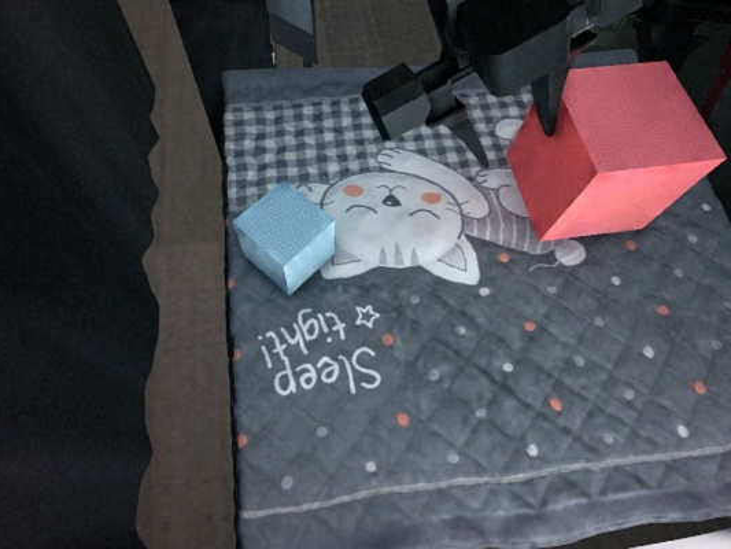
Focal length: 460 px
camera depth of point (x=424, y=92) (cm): 30.9
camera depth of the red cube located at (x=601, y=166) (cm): 32.9
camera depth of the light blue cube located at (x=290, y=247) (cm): 36.1
